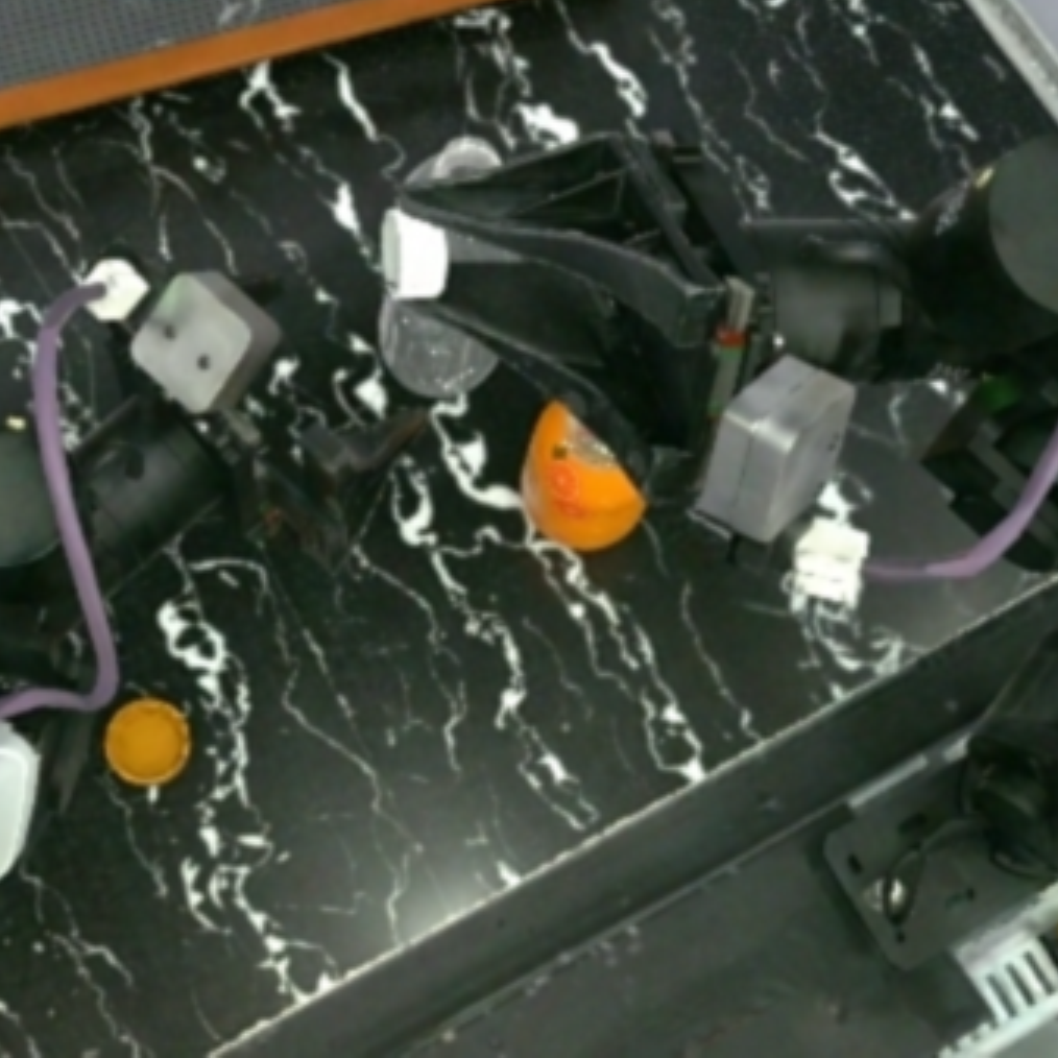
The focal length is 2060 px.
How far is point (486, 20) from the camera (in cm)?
119.2
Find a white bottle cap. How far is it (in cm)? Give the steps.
Location: (414, 255)
Opposite edges: (414, 219), (414, 297)
Size in pixels = 297 - 219 = 78 px
True size ~ 2.6 cm
Depth = focal length * true size / size in pixels = 2060 * 2.6 / 78 = 68.7 cm
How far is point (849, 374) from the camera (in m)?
0.69
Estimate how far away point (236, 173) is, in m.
1.15
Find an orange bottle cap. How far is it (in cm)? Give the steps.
Location: (142, 743)
Opposite edges: (148, 701), (148, 785)
Size in pixels = 785 - 701 = 84 px
True size ~ 4.1 cm
Depth = focal length * true size / size in pixels = 2060 * 4.1 / 84 = 100.5 cm
